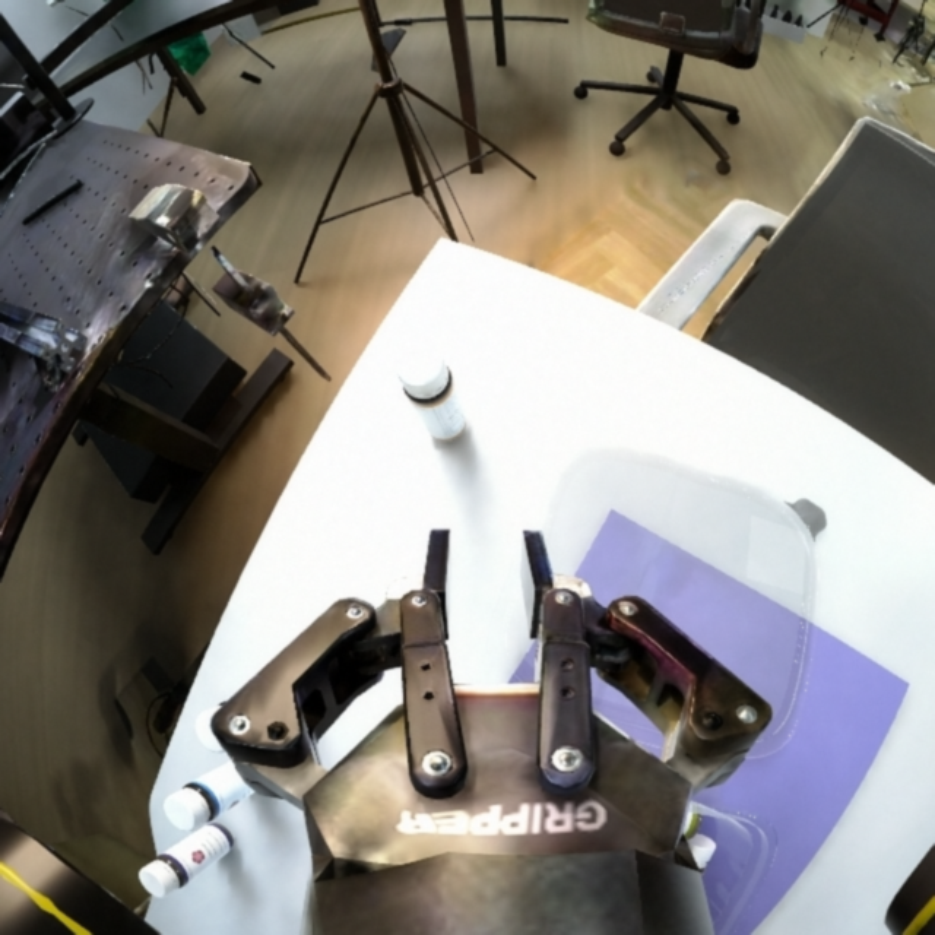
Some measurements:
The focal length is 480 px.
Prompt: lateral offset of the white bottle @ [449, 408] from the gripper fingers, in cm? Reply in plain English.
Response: The side-to-side move that centers the gripper on the white bottle @ [449, 408] is 1.6cm to the left.

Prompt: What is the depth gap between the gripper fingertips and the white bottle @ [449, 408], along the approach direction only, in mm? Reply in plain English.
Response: Depth-wise, along the approach, the white bottle @ [449, 408] lies in front of the fingers by 69mm.

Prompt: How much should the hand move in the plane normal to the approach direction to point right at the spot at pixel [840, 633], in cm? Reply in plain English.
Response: In the tool frame, pointing the fingers straight at the spot at pixel [840, 633] calls for a shift of 22.3cm to the right and 8.0cm down.

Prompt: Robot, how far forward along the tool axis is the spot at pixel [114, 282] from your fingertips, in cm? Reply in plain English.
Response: Along where the gripper points, the separation between its tips and the spot at pixel [114, 282] is 16.4cm.

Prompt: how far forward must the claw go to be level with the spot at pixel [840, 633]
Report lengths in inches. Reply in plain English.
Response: To be level with the spot at pixel [840, 633], the gripper must still advance 0.2in.

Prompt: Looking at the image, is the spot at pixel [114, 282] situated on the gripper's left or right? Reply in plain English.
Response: To reach the spot at pixel [114, 282], the hand has to go left.

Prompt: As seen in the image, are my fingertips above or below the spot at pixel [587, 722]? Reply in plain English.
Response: The fingertips appear above the spot at pixel [587, 722] in the image.

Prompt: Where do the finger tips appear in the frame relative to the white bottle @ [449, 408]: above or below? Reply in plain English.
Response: In the frame, the finger tips are below the white bottle @ [449, 408].

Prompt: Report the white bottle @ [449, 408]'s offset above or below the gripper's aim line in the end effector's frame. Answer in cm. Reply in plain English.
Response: In the gripper's own frame, the vertical correction needed to align with the white bottle @ [449, 408] is 3.5cm up.

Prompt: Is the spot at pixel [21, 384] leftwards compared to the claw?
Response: yes

